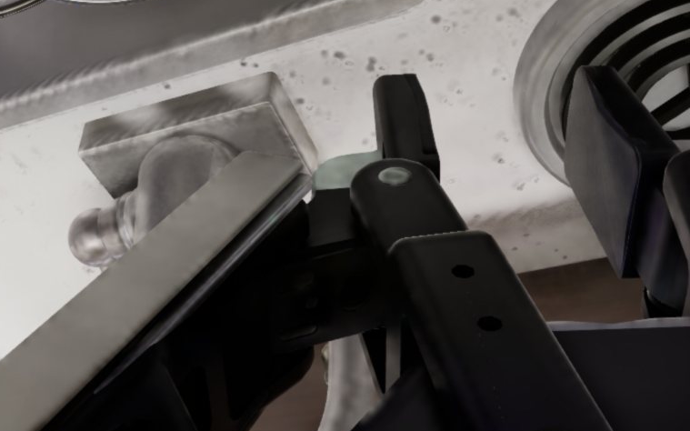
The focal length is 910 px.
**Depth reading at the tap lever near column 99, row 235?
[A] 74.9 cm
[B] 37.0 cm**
B

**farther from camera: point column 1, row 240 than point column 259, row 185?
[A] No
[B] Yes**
B

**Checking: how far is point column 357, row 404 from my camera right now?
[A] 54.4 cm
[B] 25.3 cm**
B

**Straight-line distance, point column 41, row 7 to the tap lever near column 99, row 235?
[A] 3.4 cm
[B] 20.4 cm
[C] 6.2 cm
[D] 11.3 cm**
D

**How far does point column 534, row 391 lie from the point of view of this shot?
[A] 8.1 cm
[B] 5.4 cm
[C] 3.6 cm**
A

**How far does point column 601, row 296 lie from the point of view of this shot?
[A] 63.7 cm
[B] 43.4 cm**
B

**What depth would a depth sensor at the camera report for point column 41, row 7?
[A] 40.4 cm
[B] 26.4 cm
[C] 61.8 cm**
A

